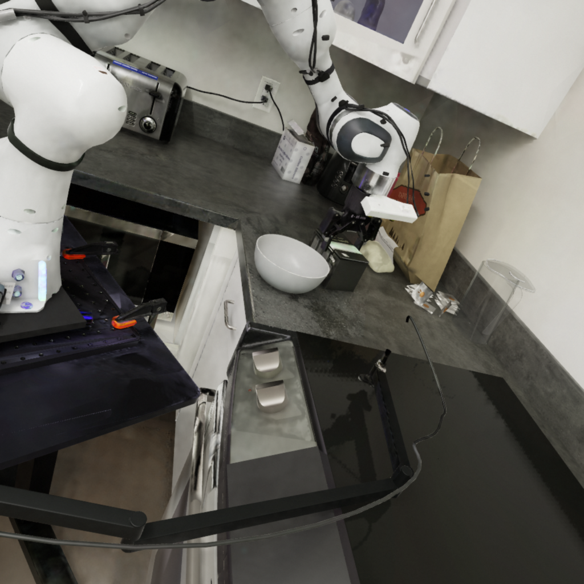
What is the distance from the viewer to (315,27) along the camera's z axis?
2.471 ft

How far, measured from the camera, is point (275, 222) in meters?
1.335

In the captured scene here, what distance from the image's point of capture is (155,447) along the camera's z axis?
63.92 inches

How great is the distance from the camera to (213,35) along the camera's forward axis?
158.6 centimetres

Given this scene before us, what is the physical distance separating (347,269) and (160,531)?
739 mm

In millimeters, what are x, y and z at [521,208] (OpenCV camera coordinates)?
(593, -216, 1247)

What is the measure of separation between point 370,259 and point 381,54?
512 millimetres

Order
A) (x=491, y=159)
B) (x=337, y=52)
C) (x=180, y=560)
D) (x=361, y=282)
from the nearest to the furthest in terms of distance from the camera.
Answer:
(x=180, y=560), (x=361, y=282), (x=491, y=159), (x=337, y=52)

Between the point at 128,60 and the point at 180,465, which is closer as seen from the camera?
the point at 180,465

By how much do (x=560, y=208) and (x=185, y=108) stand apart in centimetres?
122.7

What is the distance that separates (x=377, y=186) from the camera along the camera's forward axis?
102.1cm

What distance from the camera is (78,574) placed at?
4.033 ft

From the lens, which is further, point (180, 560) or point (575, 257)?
point (575, 257)

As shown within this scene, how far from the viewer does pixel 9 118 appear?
4.015 feet

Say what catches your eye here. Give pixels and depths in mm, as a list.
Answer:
- clear jug [475, 304]: 1159 mm
- white bowl [304, 271]: 1114 mm
- white box [301, 149]: 1641 mm
- range knob [263, 369]: 799 mm

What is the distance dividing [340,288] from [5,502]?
826 mm

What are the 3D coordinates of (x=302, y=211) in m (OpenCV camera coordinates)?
(0.033, -0.248, 1.491)

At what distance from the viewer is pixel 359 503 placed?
0.618 metres
